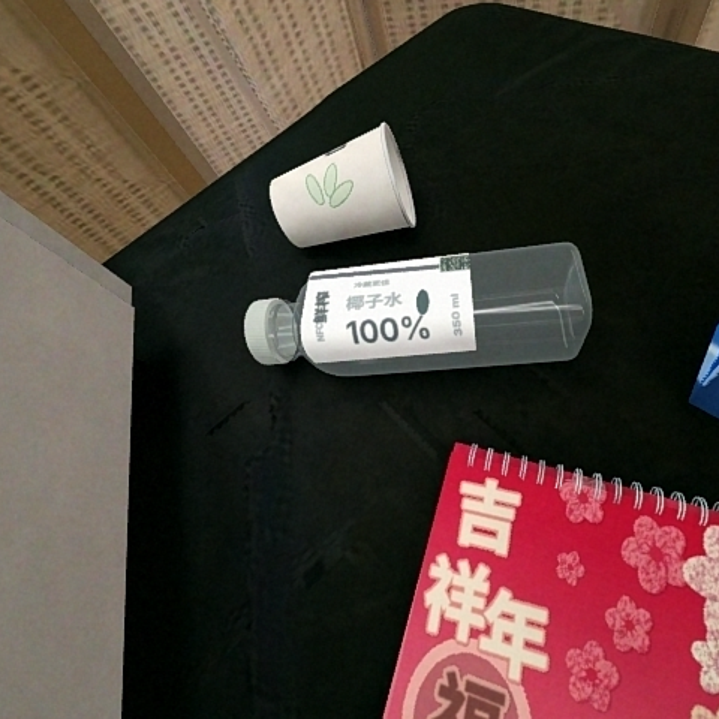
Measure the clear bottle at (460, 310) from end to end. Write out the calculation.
True size ≈ 16.8 cm
Endpoints: (268, 328), (591, 299)
Size in pixels = √((591 − 268)² + (328 − 299)²) = 324 px
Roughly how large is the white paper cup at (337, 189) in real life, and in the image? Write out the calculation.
True size ≈ 10.3 cm
Endpoints: (272, 206), (405, 173)
Size in pixels = √((405 − 272)² + (206 − 173)²) = 137 px
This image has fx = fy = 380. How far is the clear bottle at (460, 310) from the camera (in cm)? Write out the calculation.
Distance = focal length × true size / size in pixels = 380 × 16.8 / 324 = 19.7 cm
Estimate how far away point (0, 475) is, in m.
0.132
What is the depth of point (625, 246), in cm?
24.2
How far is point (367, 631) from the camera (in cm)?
17.4
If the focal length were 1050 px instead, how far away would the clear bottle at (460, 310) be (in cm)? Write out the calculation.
Distance = focal length × true size / size in pixels = 1050 × 16.8 / 324 = 54.4 cm
